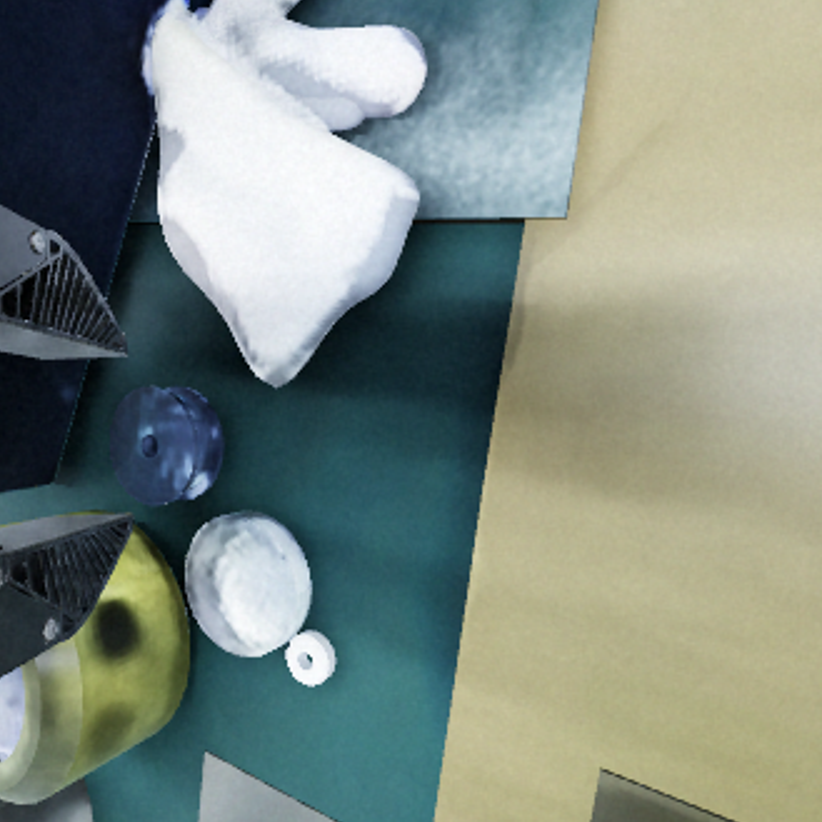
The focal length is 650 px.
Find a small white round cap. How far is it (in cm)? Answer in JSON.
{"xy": [253, 590], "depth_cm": 20.5}
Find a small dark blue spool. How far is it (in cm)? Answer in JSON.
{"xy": [168, 448], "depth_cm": 21.4}
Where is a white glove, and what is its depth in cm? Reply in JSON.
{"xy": [303, 226], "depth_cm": 17.3}
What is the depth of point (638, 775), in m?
0.156
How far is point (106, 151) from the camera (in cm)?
20.3
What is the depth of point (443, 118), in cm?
16.9
